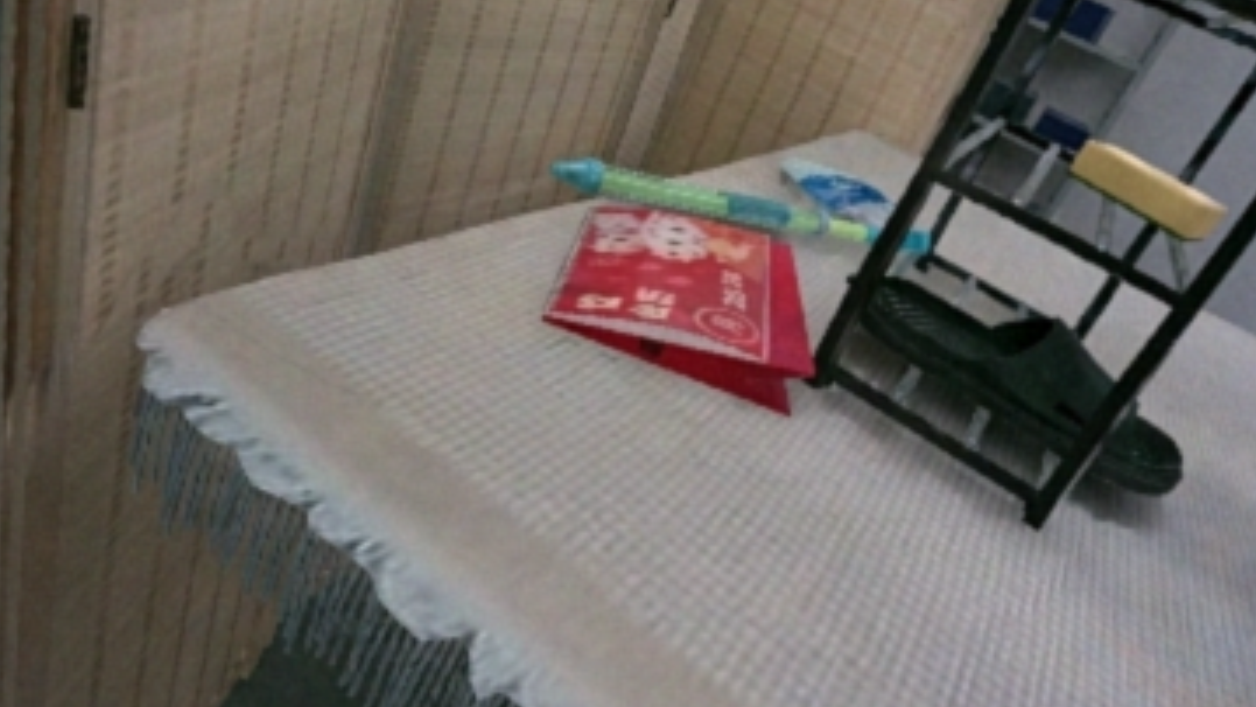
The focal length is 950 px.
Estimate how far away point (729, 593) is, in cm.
45.9
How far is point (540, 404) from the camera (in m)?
0.536
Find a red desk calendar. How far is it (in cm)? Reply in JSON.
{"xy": [722, 341], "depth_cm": 61.5}
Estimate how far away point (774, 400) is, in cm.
63.3
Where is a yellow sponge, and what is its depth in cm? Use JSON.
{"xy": [1191, 222], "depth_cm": 72.2}
